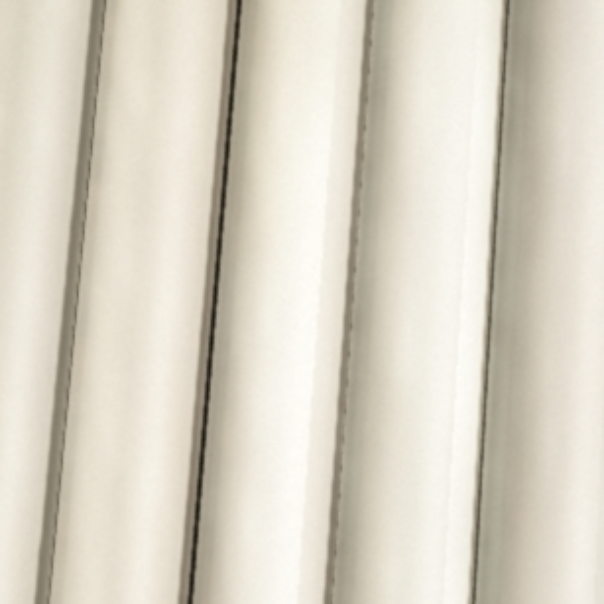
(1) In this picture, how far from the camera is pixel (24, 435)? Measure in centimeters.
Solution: 9.8cm.
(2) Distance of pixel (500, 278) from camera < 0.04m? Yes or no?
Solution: No.
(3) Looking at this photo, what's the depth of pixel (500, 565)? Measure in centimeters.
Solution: 9.2cm.
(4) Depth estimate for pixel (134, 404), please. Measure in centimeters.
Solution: 9.6cm.
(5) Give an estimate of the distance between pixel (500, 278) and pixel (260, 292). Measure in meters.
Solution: 0.016m.
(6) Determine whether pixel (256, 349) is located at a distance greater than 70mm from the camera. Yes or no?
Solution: Yes.
